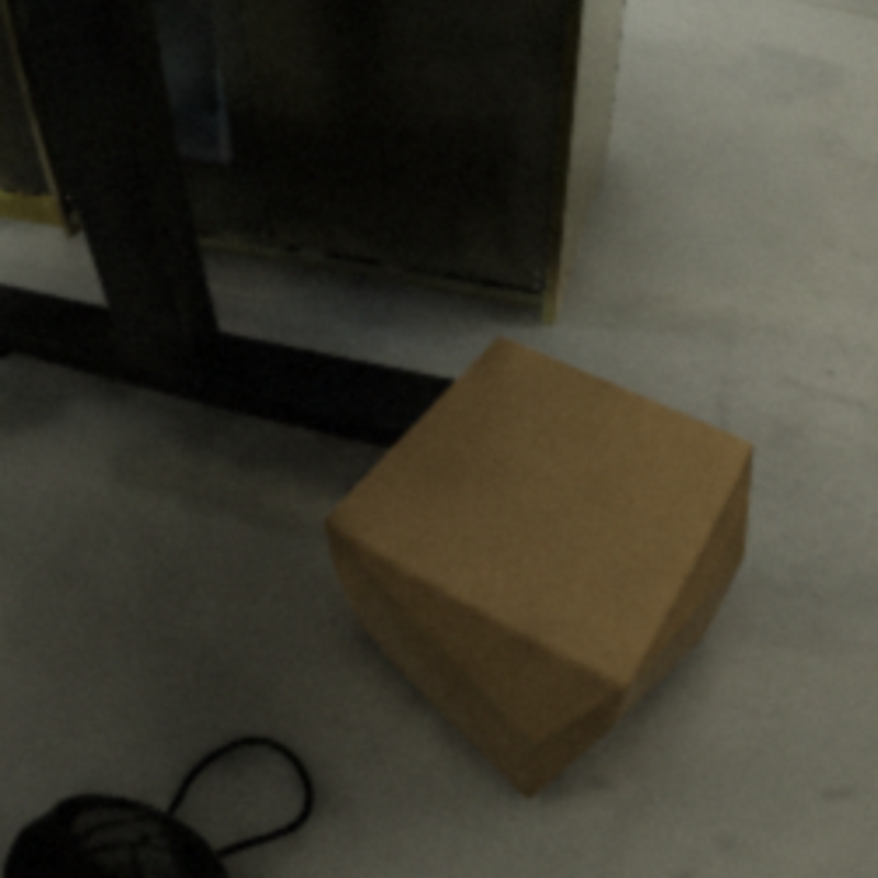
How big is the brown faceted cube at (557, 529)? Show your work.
Real size ≈ 23.0 cm
Endpoints: (409, 678), (678, 409)
Size in the image = sqrt((678 - 409)^2 + (678 - 409)^2) = 380 px
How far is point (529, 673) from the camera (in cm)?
36.6
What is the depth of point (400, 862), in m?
0.421
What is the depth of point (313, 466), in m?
0.660
